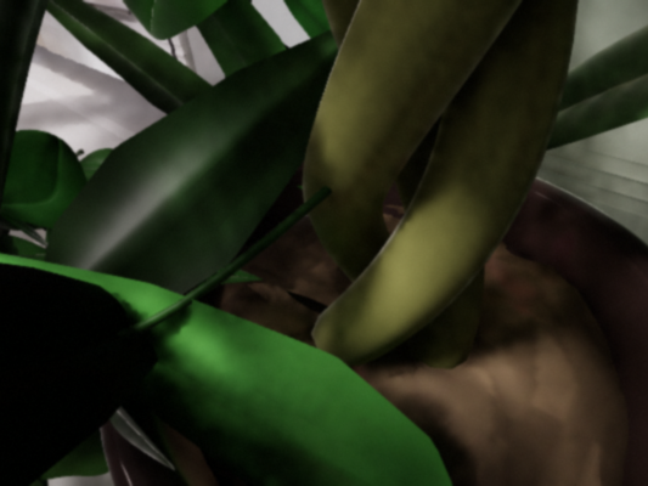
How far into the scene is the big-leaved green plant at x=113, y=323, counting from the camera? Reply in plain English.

From the viewpoint of this photo, the big-leaved green plant at x=113, y=323 is 0.09 m away.

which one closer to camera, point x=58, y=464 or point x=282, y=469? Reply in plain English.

In this photo, of point x=58, y=464 and point x=282, y=469, the one closer to the camera is point x=282, y=469.

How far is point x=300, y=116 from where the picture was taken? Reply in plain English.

The scene depth at point x=300, y=116 is 0.10 m.

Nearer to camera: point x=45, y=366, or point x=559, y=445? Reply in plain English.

Between point x=45, y=366 and point x=559, y=445, the one more in the foreground is point x=45, y=366.

